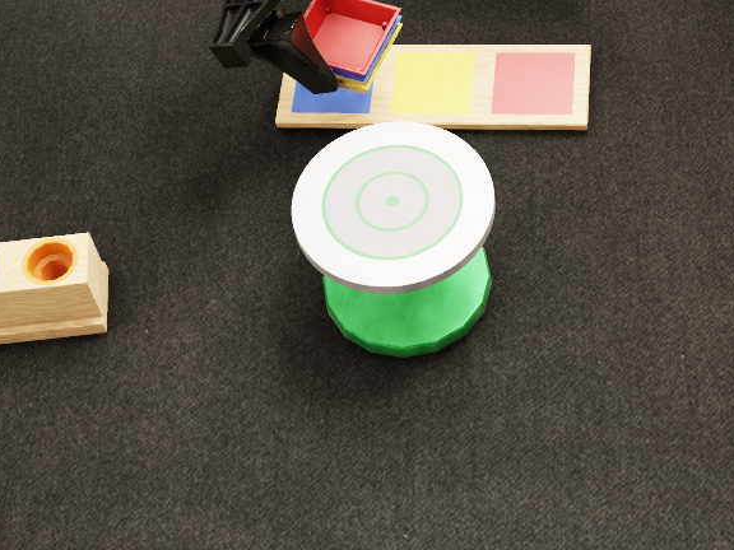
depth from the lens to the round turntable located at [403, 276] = 39.0 inches
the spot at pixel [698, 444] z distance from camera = 39.9 inches
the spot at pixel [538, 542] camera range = 39.1 inches
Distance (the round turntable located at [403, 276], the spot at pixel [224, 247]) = 7.2 inches
